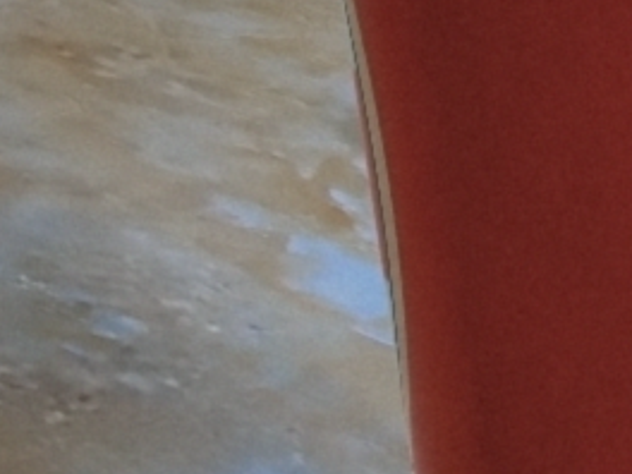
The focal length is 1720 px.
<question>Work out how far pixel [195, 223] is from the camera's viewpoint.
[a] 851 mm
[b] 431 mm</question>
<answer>b</answer>
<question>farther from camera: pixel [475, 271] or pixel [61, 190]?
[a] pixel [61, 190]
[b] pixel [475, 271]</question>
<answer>a</answer>
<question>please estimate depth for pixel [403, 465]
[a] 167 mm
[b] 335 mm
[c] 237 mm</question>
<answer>b</answer>
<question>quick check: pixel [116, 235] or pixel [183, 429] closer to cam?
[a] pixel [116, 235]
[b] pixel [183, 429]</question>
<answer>b</answer>
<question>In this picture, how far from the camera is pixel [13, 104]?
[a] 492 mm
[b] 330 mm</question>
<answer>a</answer>
